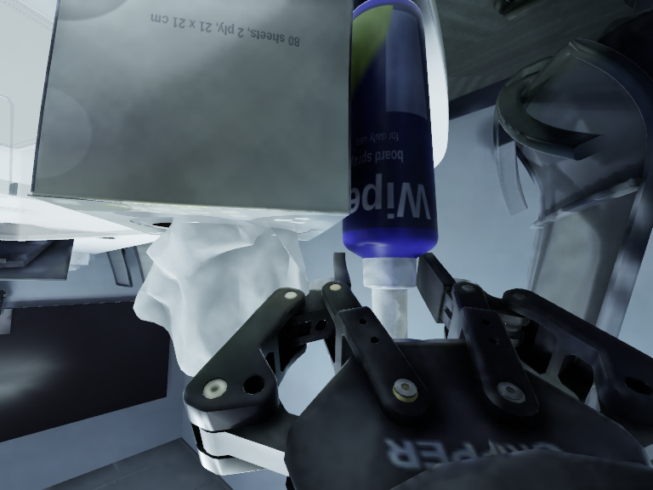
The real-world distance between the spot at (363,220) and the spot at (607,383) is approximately 100 mm.
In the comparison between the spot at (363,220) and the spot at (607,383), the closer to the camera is the spot at (607,383).
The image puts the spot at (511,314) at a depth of 118 mm.
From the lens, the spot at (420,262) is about 166 mm away.
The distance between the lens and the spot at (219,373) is 83 mm.
